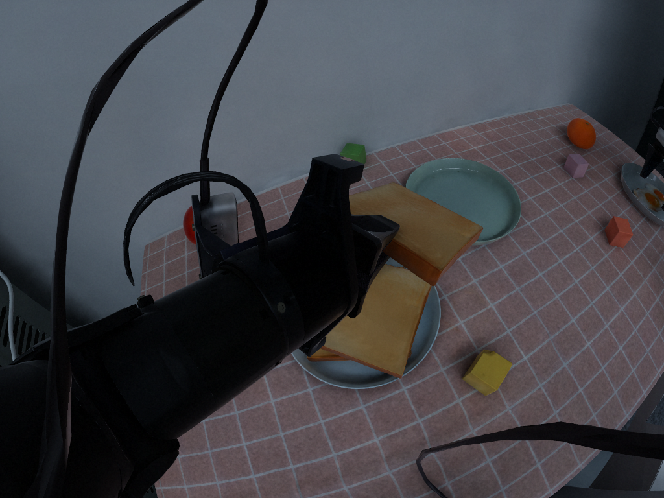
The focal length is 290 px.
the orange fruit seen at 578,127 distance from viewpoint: 430 mm
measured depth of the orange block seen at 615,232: 302 mm
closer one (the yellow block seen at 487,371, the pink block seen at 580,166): The yellow block
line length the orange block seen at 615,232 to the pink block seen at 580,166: 155 mm
